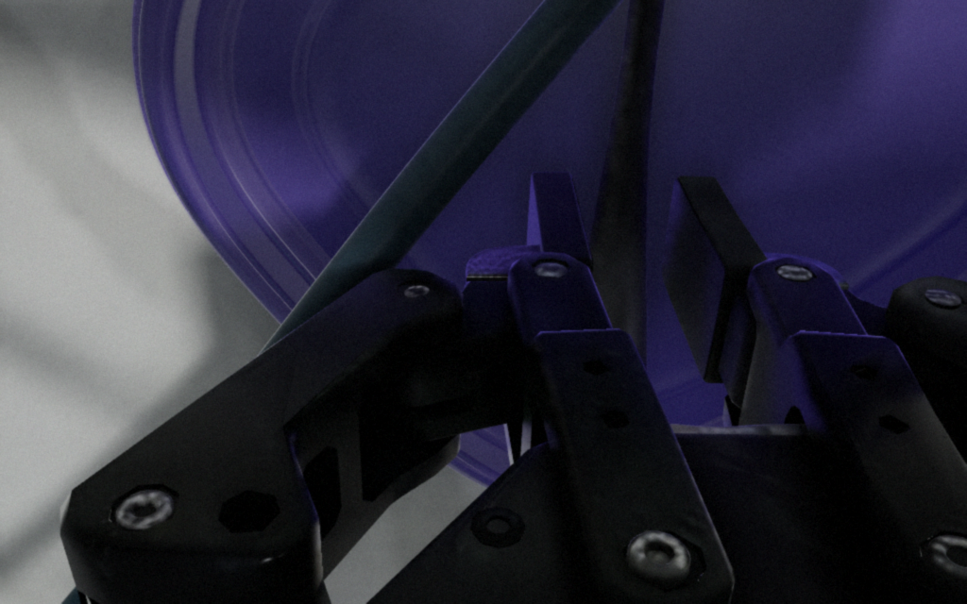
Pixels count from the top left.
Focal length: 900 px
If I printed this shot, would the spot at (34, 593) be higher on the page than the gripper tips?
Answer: no
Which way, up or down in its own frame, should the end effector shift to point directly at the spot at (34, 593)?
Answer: down
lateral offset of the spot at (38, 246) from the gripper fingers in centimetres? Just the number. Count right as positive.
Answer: -11.4
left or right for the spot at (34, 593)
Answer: left
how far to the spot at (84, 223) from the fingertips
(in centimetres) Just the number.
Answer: 10.4
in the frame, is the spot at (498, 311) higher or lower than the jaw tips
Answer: lower
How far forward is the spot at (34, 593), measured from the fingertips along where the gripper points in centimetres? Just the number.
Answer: 1.0
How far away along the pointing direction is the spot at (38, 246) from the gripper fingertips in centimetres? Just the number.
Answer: 1.0
